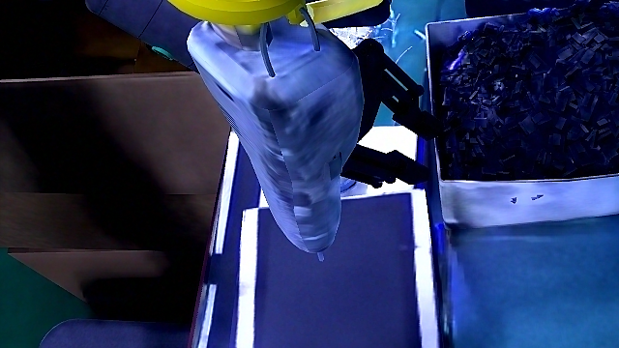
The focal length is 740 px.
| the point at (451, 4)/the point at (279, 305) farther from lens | The point at (451, 4). |
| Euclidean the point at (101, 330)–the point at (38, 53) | 506 millimetres. |
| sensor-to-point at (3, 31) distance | 1216 millimetres. |
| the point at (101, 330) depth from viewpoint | 1130 millimetres. |
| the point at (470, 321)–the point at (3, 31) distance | 987 millimetres. |
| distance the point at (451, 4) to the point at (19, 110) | 458 millimetres. |
